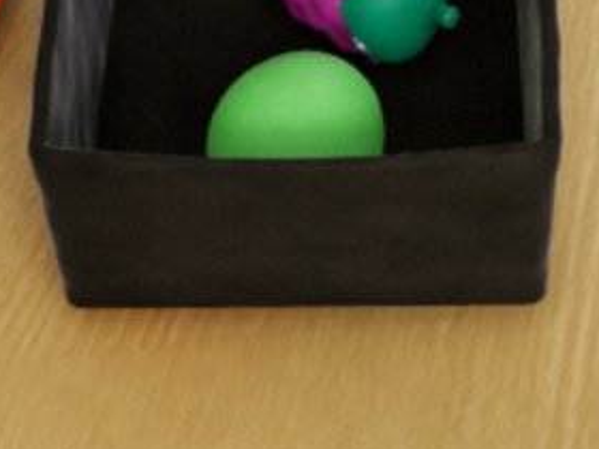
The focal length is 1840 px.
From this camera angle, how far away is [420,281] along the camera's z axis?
49.8 centimetres

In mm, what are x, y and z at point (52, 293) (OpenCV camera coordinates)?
(-70, 20, 520)

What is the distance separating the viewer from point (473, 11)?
0.58 m

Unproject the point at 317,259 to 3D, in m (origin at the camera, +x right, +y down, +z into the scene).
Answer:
(0.005, 0.009, 0.491)

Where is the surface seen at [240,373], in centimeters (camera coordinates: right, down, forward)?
(-1.6, 4.0, 49.9)

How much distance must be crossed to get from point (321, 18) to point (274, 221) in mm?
93

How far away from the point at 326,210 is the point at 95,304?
0.08 m

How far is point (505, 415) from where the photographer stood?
0.49 metres

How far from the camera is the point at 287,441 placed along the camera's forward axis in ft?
1.59

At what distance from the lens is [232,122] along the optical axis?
499 mm

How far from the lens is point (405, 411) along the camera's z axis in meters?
0.49

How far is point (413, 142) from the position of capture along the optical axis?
1.784ft

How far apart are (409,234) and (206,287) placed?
0.06 metres

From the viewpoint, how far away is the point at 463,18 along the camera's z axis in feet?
1.89

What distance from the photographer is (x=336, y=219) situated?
1.560ft
